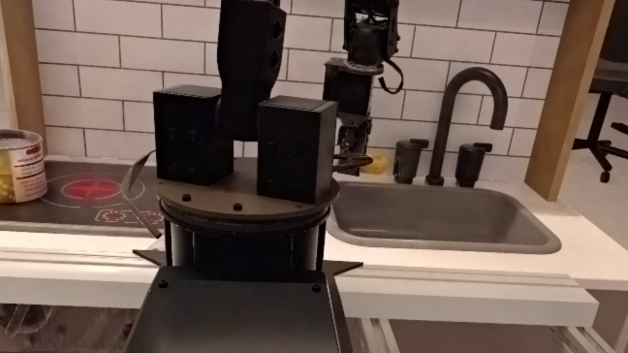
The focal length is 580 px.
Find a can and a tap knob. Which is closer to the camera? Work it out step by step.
Can: pixel (0, 170), depth ≈ 54.7 cm
Tap knob: pixel (471, 166), depth ≈ 71.2 cm
Comparison: 54.7 < 71.2
Closer: can
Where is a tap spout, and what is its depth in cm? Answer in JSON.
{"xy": [446, 120], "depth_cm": 69.7}
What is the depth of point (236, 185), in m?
0.316
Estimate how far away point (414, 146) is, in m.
0.697
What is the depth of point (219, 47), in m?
0.286
